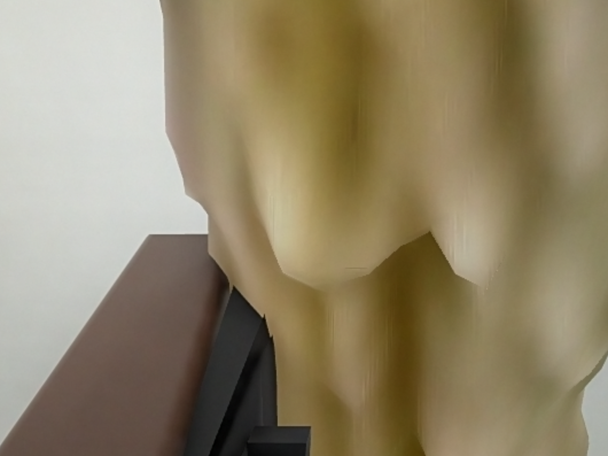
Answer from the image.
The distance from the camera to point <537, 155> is 5 cm.
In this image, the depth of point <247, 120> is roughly 5 cm.
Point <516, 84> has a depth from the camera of 5 cm.
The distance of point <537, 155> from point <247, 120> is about 1 cm.
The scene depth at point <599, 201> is 5 cm.
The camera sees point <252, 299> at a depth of 5 cm.
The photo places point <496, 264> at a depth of 5 cm.
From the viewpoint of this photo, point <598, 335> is 5 cm away.
